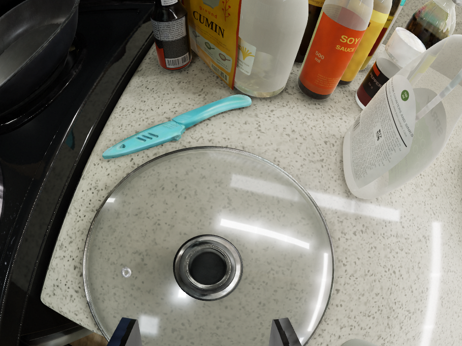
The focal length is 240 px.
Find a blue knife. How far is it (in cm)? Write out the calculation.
Location: (165, 131)
Opposite edges: (104, 159), (249, 97)
Size in pixels = √((249 − 104)² + (159 − 97)²) = 158 px
Actual size ≈ 20.0 cm
Distance = focal length × actual size ÷ size in pixels = 240 × 20.0 ÷ 158 = 30.4 cm
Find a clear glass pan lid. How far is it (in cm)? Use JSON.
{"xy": [158, 255], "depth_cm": 20.6}
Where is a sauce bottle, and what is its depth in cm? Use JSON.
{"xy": [340, 47], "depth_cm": 22.9}
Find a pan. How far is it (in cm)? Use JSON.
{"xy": [47, 34], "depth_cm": 30.4}
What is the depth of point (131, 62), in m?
0.332
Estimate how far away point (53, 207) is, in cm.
23.4
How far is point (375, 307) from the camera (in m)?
0.195
